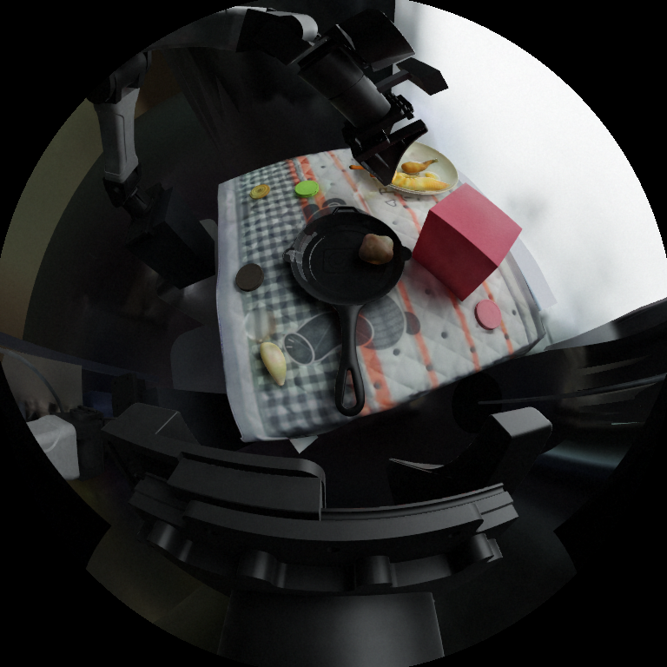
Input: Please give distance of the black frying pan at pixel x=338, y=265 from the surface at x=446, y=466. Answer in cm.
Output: 28.9 cm
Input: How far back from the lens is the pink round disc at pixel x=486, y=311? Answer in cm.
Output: 28.3 cm
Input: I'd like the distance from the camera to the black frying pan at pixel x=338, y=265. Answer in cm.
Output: 31.8 cm
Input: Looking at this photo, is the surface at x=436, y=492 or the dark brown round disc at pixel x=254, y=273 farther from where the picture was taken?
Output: The dark brown round disc at pixel x=254, y=273
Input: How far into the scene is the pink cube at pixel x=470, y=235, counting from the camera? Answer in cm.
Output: 21.4 cm
